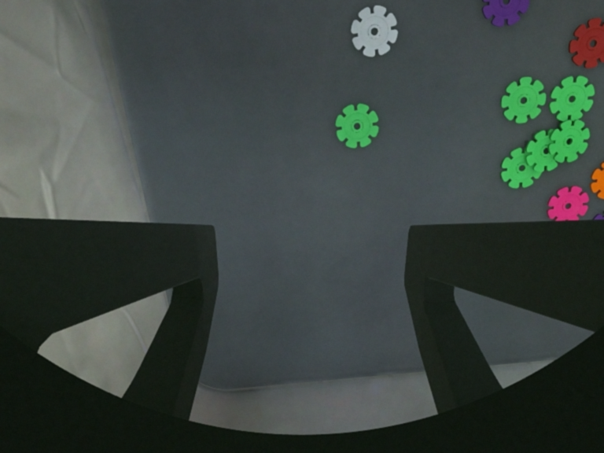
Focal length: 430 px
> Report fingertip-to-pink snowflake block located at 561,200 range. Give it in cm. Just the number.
31.8
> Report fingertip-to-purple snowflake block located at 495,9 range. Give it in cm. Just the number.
28.2
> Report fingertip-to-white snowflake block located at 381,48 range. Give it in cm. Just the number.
24.7
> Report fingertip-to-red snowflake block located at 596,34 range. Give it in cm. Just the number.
32.0
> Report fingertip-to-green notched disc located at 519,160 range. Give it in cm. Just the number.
29.0
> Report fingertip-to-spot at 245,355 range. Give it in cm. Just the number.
31.3
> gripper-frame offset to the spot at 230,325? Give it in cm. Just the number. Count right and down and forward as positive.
-6.4, +17.5, +23.1
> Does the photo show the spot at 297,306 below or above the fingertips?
below
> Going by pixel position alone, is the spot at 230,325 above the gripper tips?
no
